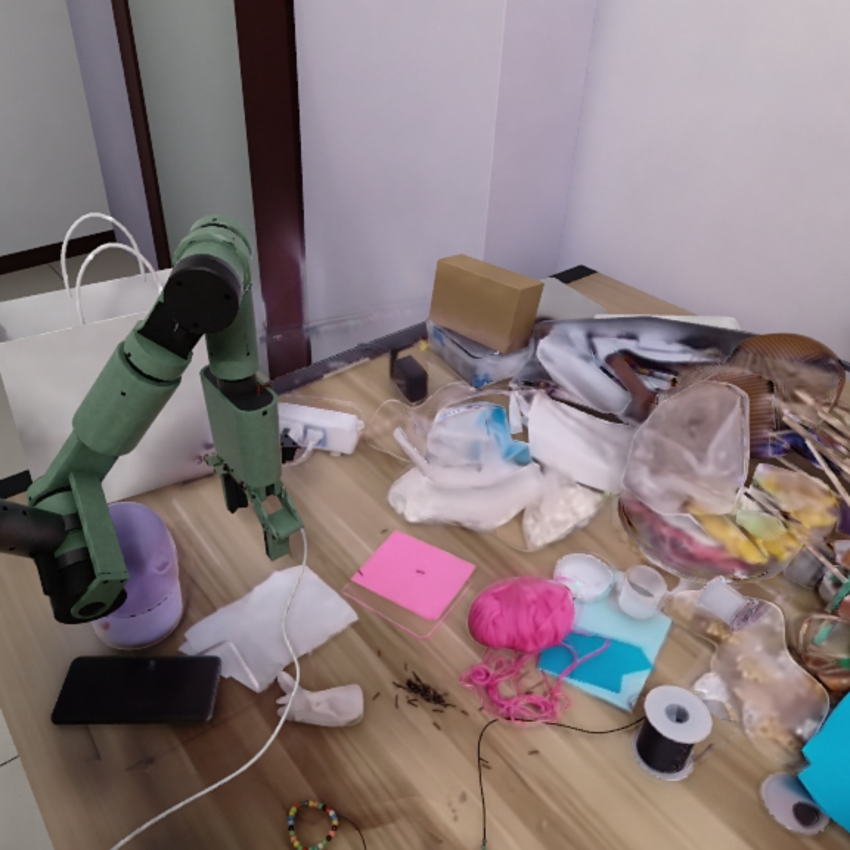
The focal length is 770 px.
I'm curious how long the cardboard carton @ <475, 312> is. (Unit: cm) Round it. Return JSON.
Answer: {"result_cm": 18}
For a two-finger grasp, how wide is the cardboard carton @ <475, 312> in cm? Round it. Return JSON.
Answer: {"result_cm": 13}
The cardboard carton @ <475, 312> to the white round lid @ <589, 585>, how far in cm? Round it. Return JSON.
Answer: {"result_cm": 49}
